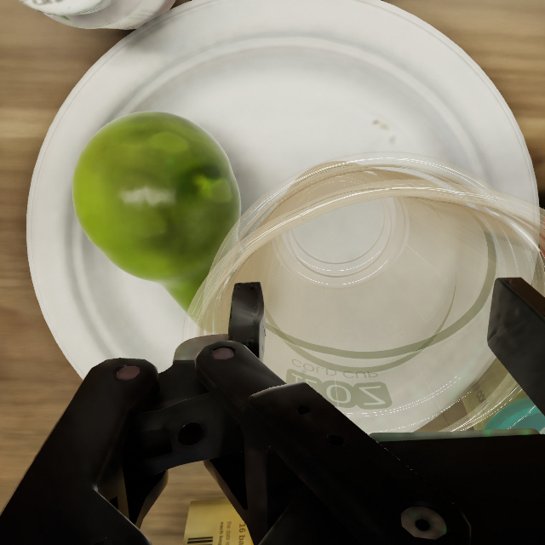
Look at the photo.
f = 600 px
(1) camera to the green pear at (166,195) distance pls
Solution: roughly 8.0 in
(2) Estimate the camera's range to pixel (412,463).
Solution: roughly 3.7 in
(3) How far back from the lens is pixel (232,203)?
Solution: roughly 8.8 in
